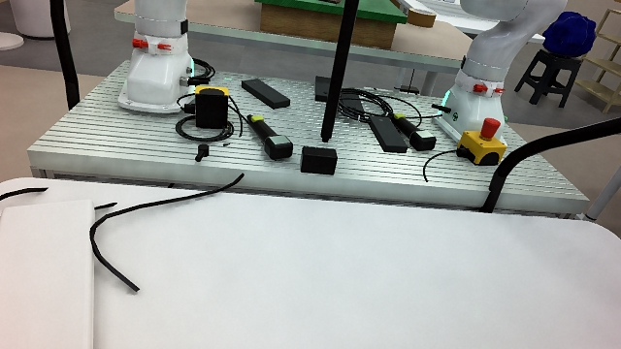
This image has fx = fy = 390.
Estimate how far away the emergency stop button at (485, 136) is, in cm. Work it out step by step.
Physical size ≈ 11.3 cm
Endpoints: (473, 164), (494, 119)
Size in the image = sqrt((494 - 473)^2 + (164 - 119)^2) = 50 px
Distance = focal length * physical size / size in the image = 390 * 11.3 / 50 = 88.1 cm
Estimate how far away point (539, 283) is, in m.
0.656
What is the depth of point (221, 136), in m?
0.825
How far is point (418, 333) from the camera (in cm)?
53.8
